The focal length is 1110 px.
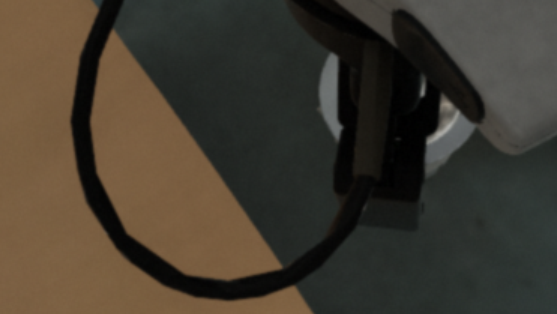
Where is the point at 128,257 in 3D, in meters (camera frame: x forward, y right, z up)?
(0.282, -0.038, -0.026)

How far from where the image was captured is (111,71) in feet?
1.40

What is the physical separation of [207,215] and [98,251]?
0.04 meters

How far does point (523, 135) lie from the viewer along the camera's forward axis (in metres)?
0.25

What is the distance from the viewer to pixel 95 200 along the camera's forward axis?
27.9cm

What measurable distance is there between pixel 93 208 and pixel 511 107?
0.346ft

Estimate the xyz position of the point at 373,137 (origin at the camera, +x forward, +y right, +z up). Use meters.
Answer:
(0.284, 0.024, 0.005)

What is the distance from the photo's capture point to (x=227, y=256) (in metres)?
0.40

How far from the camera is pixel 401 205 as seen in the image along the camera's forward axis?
0.35m

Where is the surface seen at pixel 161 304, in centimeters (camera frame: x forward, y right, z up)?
(39.6, -4.2, -5.2)

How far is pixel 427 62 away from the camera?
268mm

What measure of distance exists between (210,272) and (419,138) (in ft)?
0.31

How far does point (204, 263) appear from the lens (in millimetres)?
398

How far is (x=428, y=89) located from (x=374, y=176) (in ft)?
0.33

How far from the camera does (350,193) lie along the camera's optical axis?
11.17 inches

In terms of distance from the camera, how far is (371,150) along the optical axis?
283 millimetres
